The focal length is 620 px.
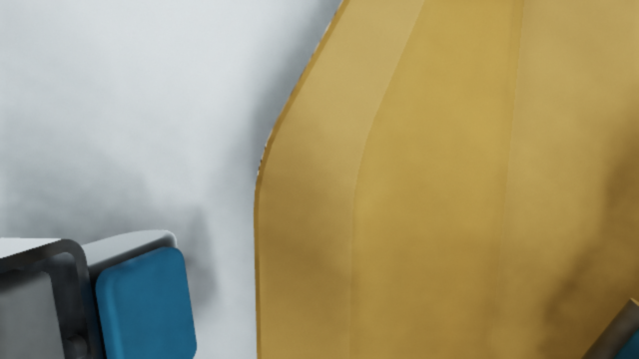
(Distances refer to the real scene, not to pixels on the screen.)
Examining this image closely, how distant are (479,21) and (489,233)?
46 millimetres

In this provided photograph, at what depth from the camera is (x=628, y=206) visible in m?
0.14

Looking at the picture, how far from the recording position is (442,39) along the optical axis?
0.10 m

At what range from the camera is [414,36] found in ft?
0.33

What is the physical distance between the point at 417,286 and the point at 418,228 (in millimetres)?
12

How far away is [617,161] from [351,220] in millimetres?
67

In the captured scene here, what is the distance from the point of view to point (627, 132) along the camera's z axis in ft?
0.43

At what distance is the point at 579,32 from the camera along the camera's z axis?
124mm

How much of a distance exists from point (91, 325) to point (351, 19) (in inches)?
2.47

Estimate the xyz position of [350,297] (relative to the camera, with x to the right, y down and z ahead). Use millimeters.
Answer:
(5, 20, 106)

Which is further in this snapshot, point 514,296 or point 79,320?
point 514,296

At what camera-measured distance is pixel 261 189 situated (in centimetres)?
9.9

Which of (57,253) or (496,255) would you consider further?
(496,255)

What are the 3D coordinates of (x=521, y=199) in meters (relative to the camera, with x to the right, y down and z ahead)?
(0.043, 0.004, 0.133)

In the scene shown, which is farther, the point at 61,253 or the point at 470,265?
the point at 470,265

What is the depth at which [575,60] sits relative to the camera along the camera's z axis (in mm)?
125

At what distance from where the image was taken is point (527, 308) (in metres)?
0.14

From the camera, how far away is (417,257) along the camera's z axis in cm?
11.6

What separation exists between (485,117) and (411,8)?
3.3 cm

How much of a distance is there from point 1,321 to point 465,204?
84 millimetres

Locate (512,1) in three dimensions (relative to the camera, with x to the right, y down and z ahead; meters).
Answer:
(0.037, -0.034, 0.118)
